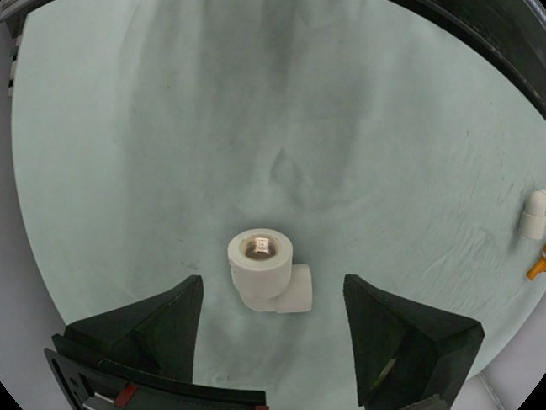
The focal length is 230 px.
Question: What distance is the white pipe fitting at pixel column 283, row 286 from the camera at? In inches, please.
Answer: 4.9 inches

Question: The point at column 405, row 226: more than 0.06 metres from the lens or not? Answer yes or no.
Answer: Yes

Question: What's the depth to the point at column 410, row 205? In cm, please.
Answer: 14.4 centimetres

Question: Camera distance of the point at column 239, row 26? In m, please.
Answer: 0.099 metres

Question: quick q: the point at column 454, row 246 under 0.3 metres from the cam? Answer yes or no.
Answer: Yes

